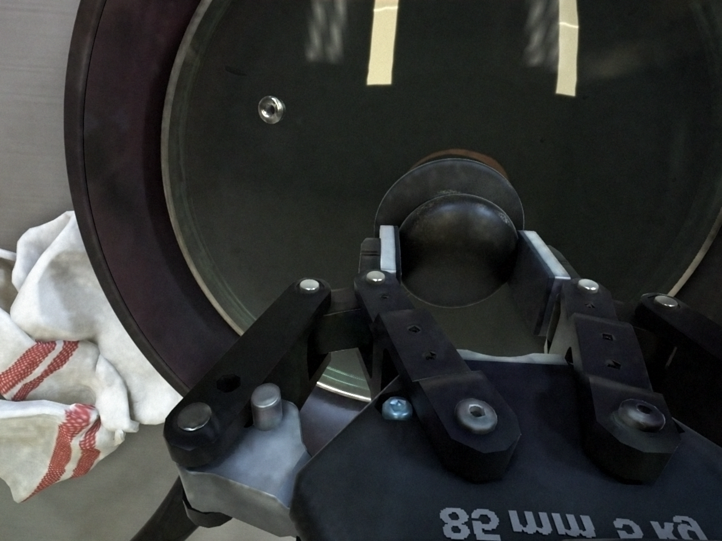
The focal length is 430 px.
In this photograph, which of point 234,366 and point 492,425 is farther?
point 234,366

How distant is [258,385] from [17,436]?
0.268m

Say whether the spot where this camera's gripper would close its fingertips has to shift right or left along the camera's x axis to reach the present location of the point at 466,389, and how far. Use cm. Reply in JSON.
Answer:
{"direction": "left", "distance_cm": 1.7}

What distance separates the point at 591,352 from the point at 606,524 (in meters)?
0.035

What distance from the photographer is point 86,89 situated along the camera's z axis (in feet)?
0.503

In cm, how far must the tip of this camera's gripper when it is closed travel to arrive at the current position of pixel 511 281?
2.6

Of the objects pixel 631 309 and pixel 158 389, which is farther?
pixel 158 389

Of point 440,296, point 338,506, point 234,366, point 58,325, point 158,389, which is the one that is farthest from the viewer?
point 158,389

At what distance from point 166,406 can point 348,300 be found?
0.641 ft

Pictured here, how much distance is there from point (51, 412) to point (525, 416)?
263mm

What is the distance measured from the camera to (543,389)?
0.289 ft

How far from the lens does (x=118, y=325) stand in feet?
0.805

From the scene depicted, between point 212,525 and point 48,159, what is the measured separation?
221 mm

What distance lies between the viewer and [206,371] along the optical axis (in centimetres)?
23.1

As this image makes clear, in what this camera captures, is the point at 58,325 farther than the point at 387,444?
Yes

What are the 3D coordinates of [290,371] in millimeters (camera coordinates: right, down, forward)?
(-16, 23, 100)

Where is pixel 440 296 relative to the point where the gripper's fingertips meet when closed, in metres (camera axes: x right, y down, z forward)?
(-0.006, 0.018, -0.008)

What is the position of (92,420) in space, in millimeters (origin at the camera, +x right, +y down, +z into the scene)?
(-157, 87, 252)

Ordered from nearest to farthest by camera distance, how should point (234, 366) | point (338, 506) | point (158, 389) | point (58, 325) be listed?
point (338, 506)
point (234, 366)
point (58, 325)
point (158, 389)

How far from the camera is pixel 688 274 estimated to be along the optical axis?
0.203m

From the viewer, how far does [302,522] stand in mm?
65

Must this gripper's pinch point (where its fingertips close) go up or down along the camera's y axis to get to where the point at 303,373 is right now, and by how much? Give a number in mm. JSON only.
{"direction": "down", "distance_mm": 35}

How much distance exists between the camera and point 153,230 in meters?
0.209

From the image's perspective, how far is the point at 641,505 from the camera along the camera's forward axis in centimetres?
6.7

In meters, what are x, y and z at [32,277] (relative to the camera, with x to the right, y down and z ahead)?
(-0.155, 0.003, 0.204)

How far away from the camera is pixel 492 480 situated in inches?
2.74

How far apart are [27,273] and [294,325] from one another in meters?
0.194
